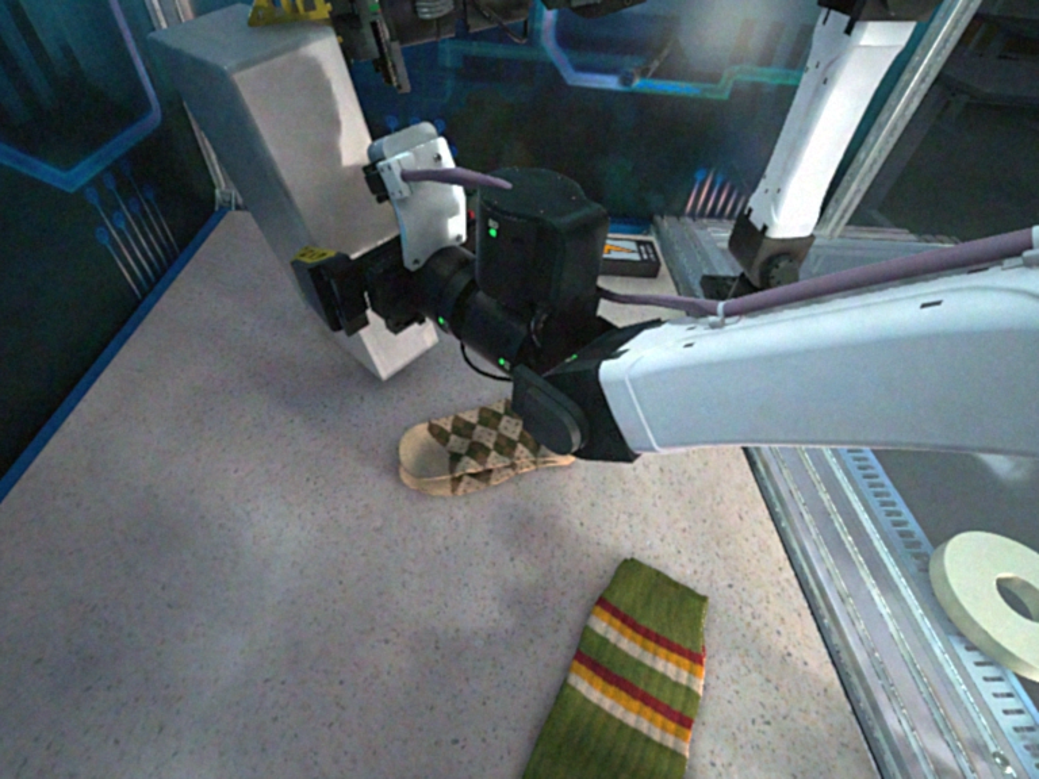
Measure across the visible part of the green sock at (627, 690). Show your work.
Actual size ~ 9.4 cm
Edges: (570, 666), (695, 719)
Apparent size = sqrt((695 - 570)**2 + (719 - 666)**2) = 136 px
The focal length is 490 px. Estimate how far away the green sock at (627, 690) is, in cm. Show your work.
Depth = focal length * actual size / apparent size = 490 * 9.4 / 136 = 33.9 cm
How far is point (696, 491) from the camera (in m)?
0.494
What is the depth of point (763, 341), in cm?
18.8
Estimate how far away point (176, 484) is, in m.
0.452
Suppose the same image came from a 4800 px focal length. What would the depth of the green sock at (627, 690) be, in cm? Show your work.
Depth = focal length * actual size / apparent size = 4800 * 9.4 / 136 = 331.8 cm
